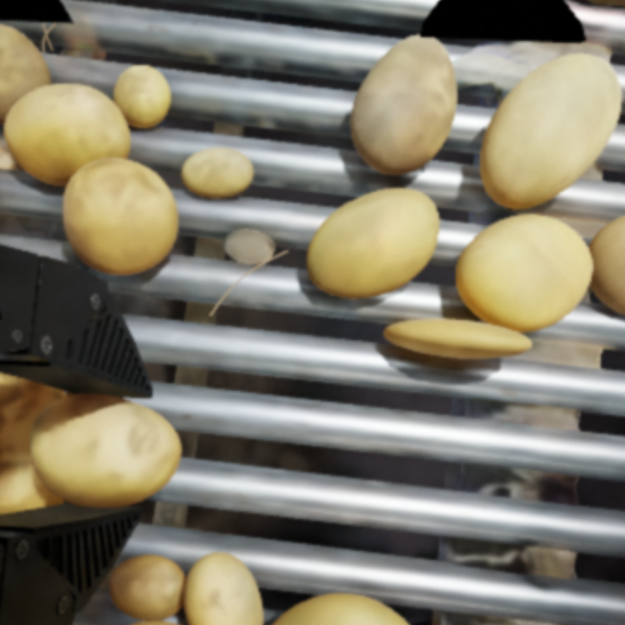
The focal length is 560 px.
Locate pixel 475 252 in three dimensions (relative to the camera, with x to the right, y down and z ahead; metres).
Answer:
(0.068, -0.022, 0.239)

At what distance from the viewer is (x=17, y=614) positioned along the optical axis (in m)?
0.12

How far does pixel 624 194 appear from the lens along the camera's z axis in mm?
273

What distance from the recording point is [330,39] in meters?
0.29

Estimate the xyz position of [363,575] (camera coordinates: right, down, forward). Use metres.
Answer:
(0.022, 0.115, 0.225)

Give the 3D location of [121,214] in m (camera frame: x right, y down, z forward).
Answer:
(-0.076, -0.036, 0.234)

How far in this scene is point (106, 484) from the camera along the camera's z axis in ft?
0.58

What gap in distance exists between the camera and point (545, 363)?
25.6 cm

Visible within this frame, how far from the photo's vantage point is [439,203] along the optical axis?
0.28 metres

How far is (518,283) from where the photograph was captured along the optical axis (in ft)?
0.74

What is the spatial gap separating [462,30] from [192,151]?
0.893ft

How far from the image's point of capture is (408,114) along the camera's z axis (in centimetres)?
24.9

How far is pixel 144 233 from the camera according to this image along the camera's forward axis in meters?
0.24
